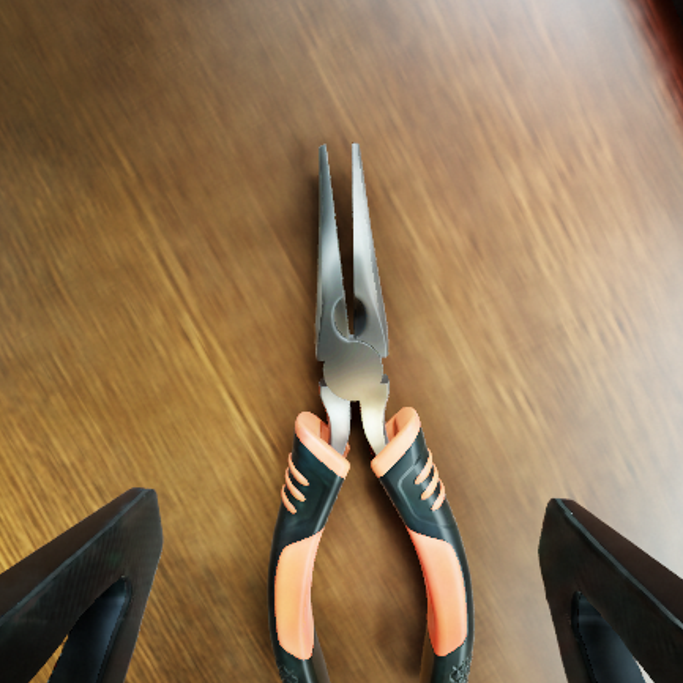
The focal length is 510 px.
Pixel (278,48) — depth? Reply in plain English. The depth is 131 millimeters.
For the log: distance between pixel (224,164) and pixel (278,48)? Reply in plain English. About 34 millimeters apart.
Estimate the distance from the camera to pixel (149,412). Reply in plain English. Estimated at 155 millimeters.
For this image, determine the depth of pixel (125,355). Reply in plain English. Somewhere near 151 millimeters.
